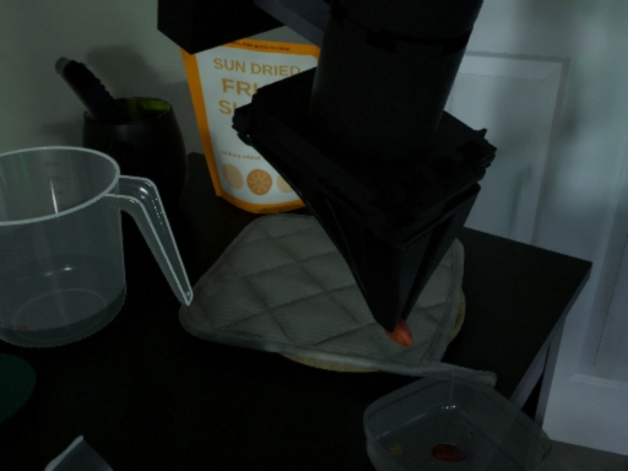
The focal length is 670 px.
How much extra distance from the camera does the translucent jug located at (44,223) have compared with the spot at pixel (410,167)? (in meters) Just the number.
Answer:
0.160
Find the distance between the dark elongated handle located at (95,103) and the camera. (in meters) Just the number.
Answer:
0.626
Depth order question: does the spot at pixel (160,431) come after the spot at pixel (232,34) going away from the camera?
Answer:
yes
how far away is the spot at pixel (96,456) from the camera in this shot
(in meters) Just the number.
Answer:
0.315
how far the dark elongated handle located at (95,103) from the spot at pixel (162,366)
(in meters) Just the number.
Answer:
0.275
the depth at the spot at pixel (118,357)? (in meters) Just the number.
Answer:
0.499
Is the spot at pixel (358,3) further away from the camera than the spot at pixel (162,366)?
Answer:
no
